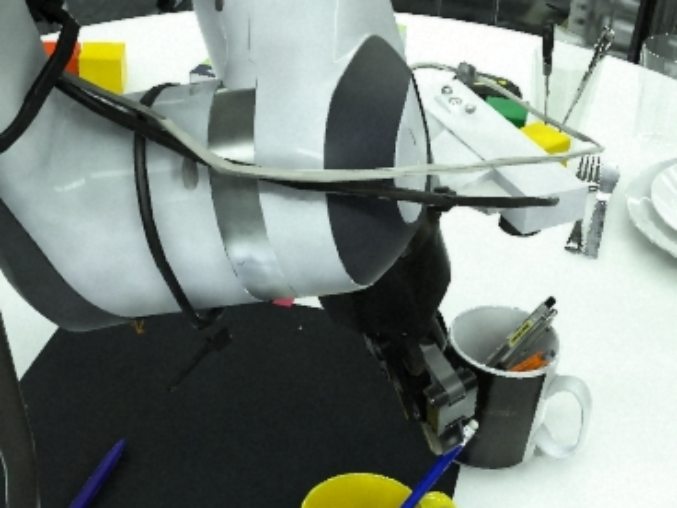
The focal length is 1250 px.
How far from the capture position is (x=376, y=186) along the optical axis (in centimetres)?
46.3

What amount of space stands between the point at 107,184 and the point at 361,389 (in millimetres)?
586

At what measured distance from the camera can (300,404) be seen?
1032 mm

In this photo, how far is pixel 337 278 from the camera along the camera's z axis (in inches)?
19.53

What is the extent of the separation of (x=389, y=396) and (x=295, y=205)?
58.8cm

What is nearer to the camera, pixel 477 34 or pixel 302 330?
pixel 302 330

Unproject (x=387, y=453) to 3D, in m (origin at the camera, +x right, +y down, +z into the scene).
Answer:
(0.039, 0.158, 0.985)

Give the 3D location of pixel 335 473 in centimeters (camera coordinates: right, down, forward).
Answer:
(-0.2, 17.0, 96.3)

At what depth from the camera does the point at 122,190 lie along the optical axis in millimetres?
492

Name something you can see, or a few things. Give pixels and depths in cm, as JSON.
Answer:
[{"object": "silver knife", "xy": [608, 186], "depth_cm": 136.5}, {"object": "silver black pen", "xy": [545, 323], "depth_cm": 96.0}, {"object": "empty clear glass", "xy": [674, 56], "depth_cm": 143.9}]

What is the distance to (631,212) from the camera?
1.272 m

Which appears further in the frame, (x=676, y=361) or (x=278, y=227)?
(x=676, y=361)

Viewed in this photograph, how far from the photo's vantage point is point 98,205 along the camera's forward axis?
49.4cm

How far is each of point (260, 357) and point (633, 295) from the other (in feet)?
1.218

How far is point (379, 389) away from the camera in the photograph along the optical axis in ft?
3.452

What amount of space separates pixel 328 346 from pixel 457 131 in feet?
1.496

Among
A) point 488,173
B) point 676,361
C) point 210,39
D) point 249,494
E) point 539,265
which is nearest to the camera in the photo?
point 210,39

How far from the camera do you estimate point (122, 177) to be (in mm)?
492
